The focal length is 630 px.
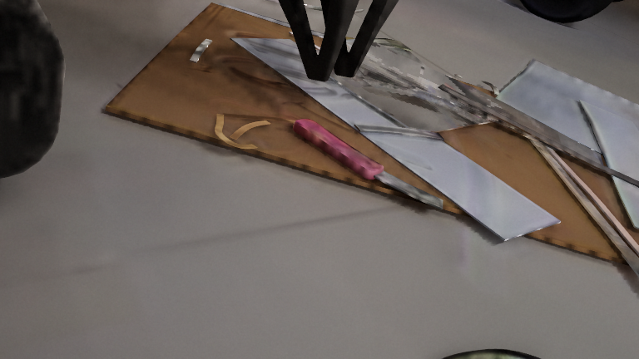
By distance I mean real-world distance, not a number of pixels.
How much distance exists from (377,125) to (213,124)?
0.133m

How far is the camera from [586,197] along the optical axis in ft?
1.550

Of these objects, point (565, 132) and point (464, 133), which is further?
point (565, 132)

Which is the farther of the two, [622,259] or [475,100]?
[475,100]

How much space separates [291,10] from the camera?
1.240 feet

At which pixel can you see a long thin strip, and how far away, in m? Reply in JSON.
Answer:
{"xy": [552, 152], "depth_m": 0.535}

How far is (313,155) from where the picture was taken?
0.401 m

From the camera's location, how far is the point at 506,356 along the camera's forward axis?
273 millimetres

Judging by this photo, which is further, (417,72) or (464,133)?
(417,72)

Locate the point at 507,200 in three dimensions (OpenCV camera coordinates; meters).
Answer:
(0.127, 0.014, 0.425)

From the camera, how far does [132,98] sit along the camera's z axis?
39.5 centimetres

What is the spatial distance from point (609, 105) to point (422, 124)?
386mm

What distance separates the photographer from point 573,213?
44.6cm

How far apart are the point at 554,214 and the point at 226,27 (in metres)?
0.328

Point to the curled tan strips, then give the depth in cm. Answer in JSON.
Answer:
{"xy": [220, 120], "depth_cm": 40.0}

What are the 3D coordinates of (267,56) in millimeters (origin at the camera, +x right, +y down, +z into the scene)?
(-44, -104, 531)

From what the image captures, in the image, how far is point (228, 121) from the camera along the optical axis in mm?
408

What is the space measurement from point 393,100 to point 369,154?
10.8 cm

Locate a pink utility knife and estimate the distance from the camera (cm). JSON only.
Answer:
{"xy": [305, 131], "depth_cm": 41.3}

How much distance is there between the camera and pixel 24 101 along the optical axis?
0.708 ft
